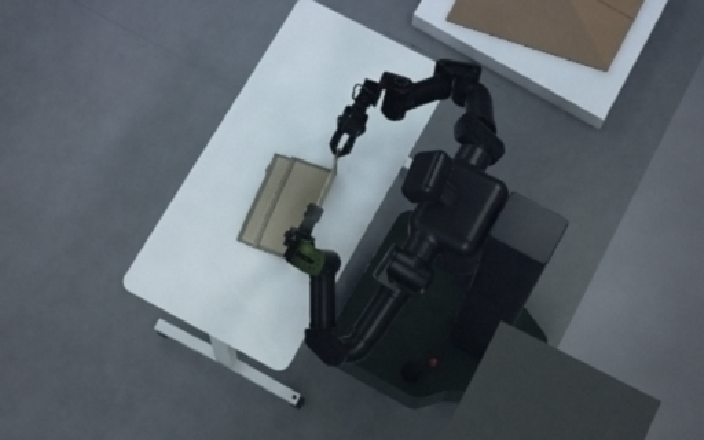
How far into the scene is the white box at (521, 63), counting from the camera? Measure in m. Reply in plain English.
Its depth is about 5.38 metres.
Next, the distance between the white box at (521, 63) and the surface at (598, 37). Measure in m. Reply in plain English.
0.33 metres
the depth at the surface at (653, 101)? Measure in m. Reply in plain English.
Approximately 5.45 metres.
Which would the camera see as farther away: the surface at (299, 173) or the surface at (600, 290)? Reply in plain English.
The surface at (600, 290) is the farther one.
So how far away from us is the surface at (601, 272) in this picture? Measure in m. Reply in plain English.
Maybe 5.19 metres.
What's the depth of the surface at (36, 432) in this frame? Measure in m. Reply in plain English.
Depth: 4.94 metres.
